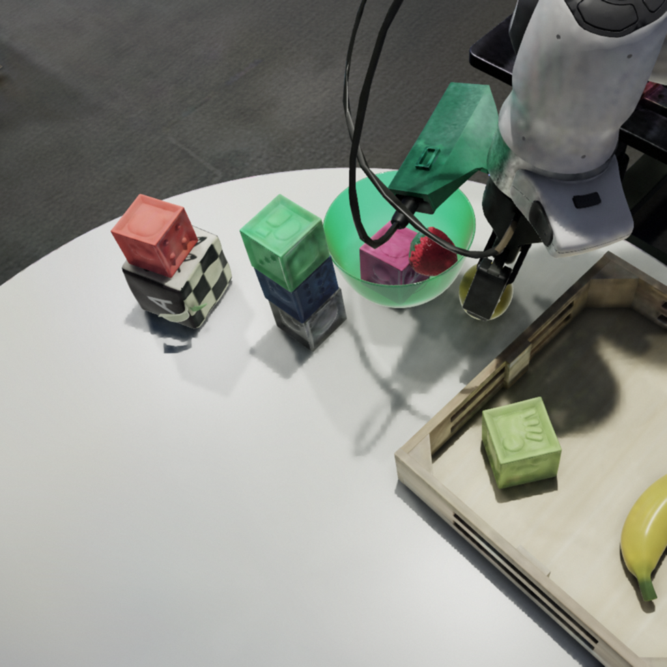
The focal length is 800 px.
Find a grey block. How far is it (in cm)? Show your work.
Location: (328, 311)
Edge pixels: (279, 328), (346, 315)
Apparent size = √((346 - 279)² + (328 - 315)²) = 68 px
Physical size ≈ 7.2 cm
Distance from the camera = focal length · physical size / apparent size = 800 · 7.2 / 68 = 84.7 cm
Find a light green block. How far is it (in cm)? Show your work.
Location: (508, 428)
Edge pixels: (512, 403), (531, 481)
Apparent size = √((531 - 512)² + (481 - 403)²) = 80 px
Physical size ≈ 7.4 cm
Distance from the camera = focal length · physical size / apparent size = 800 · 7.4 / 80 = 74.0 cm
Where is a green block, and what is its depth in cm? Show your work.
Location: (281, 251)
Edge pixels: (258, 212), (313, 271)
Apparent size = √((313 - 258)² + (271 - 212)²) = 81 px
Physical size ≈ 7.4 cm
Distance from the camera = focal length · physical size / apparent size = 800 · 7.4 / 81 = 73.1 cm
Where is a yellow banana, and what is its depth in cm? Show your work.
Location: (641, 529)
Edge pixels: (643, 491), (643, 600)
Apparent size = 600 - 491 = 109 px
Physical size ≈ 8.8 cm
Distance from the camera = focal length · physical size / apparent size = 800 · 8.8 / 109 = 64.6 cm
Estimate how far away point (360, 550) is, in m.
0.706
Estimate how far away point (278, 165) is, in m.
2.037
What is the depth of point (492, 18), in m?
2.246
